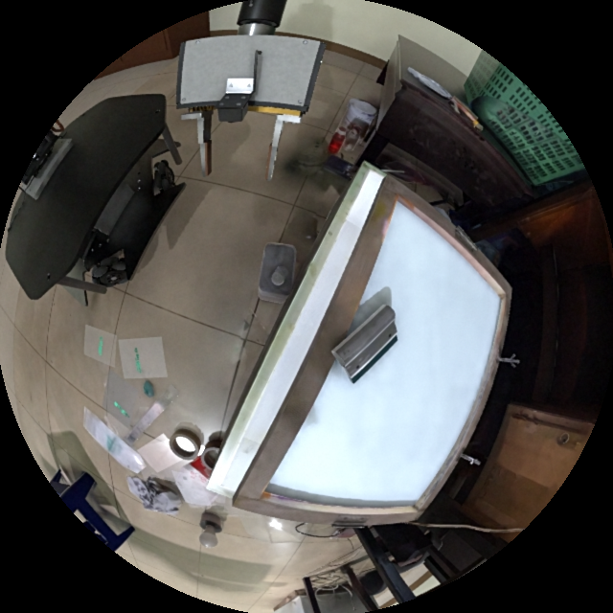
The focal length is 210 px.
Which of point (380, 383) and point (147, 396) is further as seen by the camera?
point (147, 396)

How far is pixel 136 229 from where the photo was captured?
0.38m

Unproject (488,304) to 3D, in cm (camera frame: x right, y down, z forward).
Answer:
(48.0, -0.6, 42.6)

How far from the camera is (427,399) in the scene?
0.37m

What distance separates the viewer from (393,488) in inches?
13.47

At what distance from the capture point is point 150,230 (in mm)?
392

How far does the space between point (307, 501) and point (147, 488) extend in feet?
2.03

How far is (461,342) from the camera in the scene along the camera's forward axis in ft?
1.30

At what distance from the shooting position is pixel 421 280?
1.255 feet

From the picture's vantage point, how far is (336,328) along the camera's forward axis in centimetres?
31.4

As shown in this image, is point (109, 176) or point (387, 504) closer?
point (109, 176)

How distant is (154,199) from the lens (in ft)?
1.30

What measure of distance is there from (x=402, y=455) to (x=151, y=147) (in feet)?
3.40

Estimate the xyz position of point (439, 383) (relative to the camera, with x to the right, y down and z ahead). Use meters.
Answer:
(0.282, 0.164, 0.376)

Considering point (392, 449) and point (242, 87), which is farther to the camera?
point (392, 449)

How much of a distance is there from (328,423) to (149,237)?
1.789ft

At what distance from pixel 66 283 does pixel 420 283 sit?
702 mm

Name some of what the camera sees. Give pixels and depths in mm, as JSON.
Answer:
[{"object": "grey metal squeegee", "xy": [363, 344], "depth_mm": 294}, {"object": "crumpled grey rags", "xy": [161, 497], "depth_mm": 391}, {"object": "flat rectangular sheet", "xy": [162, 453], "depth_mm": 467}, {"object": "translucent ruler", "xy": [158, 410], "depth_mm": 484}, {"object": "square printed sheet", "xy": [144, 353], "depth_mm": 491}]
